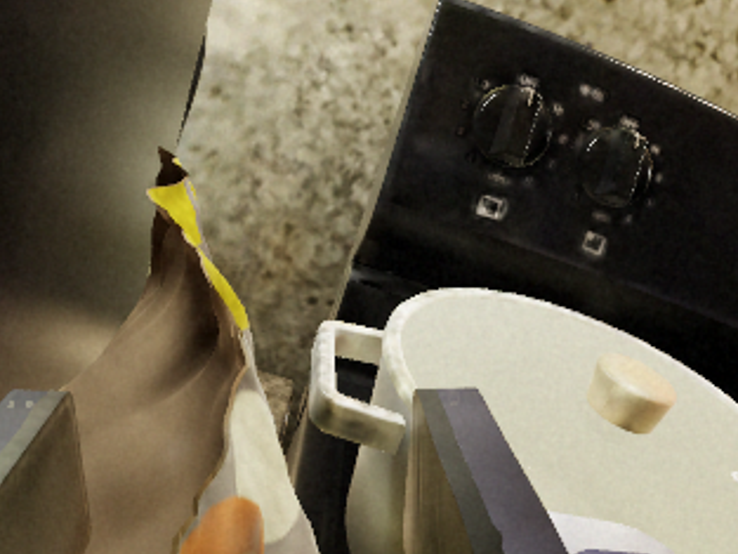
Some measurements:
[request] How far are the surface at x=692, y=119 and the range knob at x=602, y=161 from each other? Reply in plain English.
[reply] Measured point to point, the surface at x=692, y=119 and the range knob at x=602, y=161 are 81 millimeters apart.
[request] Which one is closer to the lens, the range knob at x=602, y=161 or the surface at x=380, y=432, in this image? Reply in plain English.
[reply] The range knob at x=602, y=161 and the surface at x=380, y=432 differ in depth, and the closer of them is the surface at x=380, y=432.
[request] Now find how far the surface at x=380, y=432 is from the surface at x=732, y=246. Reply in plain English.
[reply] A string stretched from the surface at x=732, y=246 to the surface at x=380, y=432 would measure 319 millimeters.
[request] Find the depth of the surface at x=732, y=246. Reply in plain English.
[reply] The z-distance from the camera to the surface at x=732, y=246 is 469 millimeters.
